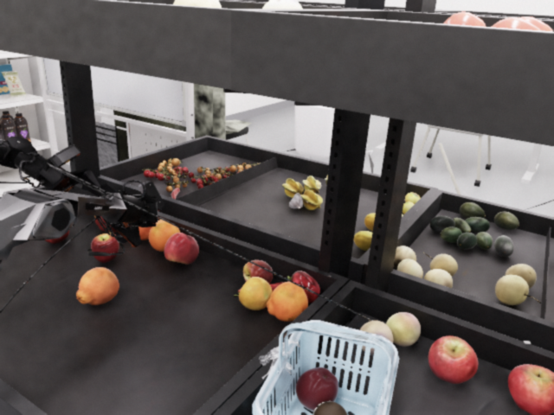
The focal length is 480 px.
* **the red apple at (445, 350) grip opening (centimetres):** 9.6
* **straight-line distance the avocado at (469, 243) to the light blue basket at (376, 390) (centimetres):** 78.6
